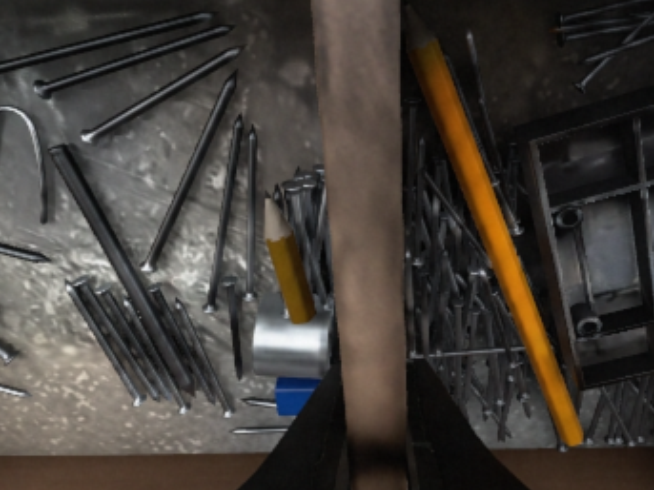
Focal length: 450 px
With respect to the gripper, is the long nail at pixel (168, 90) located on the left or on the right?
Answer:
Left
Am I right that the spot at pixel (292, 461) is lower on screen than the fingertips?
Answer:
Yes
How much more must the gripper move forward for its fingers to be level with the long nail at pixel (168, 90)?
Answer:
0.039 m
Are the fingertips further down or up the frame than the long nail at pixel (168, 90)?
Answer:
Down
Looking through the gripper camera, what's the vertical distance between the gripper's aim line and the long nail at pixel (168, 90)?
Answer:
Up 0.054 m
